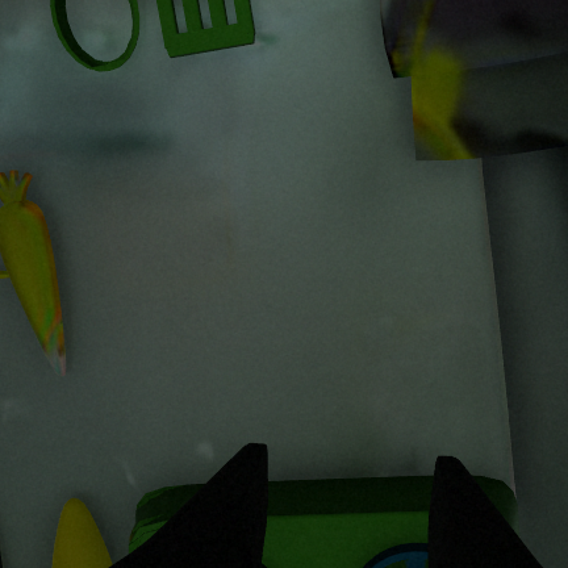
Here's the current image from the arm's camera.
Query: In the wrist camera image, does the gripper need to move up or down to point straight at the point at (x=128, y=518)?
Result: down
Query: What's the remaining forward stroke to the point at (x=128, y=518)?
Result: 0.048 metres
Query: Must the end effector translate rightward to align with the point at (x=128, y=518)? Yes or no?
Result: no
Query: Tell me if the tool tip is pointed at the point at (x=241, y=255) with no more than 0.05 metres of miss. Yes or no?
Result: yes
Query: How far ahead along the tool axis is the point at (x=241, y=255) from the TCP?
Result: 0.070 metres
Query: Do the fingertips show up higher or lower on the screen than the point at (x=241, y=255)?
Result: lower
